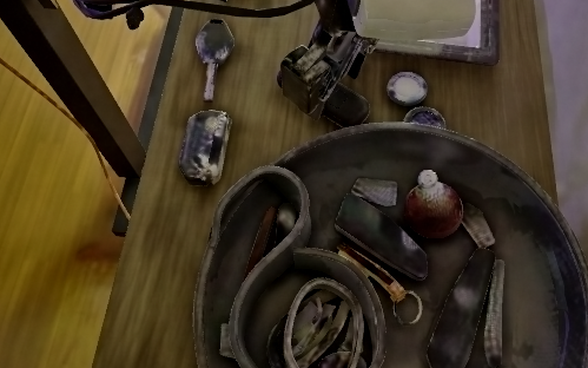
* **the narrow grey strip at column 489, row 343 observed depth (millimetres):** 389
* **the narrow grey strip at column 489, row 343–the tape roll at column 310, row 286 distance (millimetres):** 137
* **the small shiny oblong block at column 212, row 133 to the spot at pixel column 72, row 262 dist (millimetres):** 903
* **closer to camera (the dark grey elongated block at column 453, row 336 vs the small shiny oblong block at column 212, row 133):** dark grey elongated block
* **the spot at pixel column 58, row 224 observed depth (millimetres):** 1291
